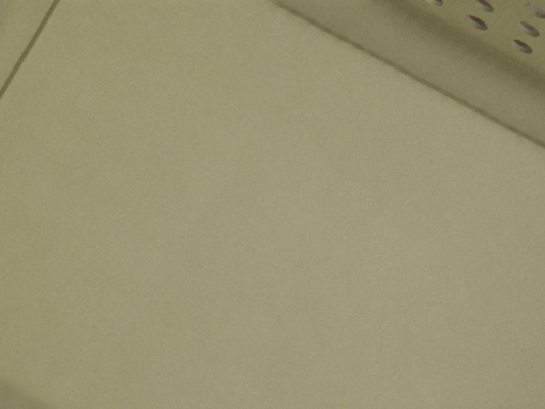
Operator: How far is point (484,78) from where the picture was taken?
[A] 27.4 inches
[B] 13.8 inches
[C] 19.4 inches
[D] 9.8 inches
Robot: A
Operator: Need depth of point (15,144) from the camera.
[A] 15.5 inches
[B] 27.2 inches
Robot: B
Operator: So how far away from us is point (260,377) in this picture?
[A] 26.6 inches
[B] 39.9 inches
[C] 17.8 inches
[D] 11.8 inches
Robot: A
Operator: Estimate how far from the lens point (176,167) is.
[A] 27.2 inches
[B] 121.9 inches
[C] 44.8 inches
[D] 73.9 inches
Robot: A
